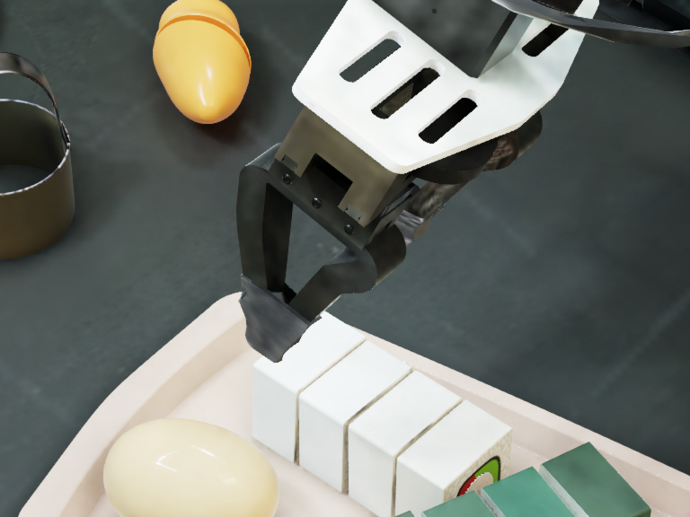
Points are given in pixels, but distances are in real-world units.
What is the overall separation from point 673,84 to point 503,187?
0.316 feet

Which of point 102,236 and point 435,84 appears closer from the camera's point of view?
point 435,84

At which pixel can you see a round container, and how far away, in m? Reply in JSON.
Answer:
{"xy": [41, 140], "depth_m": 1.079}

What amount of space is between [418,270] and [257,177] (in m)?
0.223

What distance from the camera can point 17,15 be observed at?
1.164m

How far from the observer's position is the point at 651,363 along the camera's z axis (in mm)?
1013

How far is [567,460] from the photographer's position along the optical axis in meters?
0.922

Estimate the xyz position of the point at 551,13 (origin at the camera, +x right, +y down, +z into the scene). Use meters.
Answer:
(0.058, -0.069, 0.771)

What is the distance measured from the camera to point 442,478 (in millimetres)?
919

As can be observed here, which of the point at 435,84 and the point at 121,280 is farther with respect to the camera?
the point at 121,280

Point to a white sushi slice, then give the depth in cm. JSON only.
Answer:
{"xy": [402, 403], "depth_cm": 94.3}

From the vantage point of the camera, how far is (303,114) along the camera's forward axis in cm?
80.1

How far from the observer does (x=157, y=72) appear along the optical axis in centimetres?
111.3

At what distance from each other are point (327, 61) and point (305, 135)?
0.082 ft

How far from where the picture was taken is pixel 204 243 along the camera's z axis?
1.060 metres

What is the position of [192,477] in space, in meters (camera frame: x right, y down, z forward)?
(-0.051, 0.073, 0.917)

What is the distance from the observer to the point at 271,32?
115.5cm

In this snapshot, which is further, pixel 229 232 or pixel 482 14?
pixel 229 232

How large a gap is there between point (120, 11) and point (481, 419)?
31.2 cm
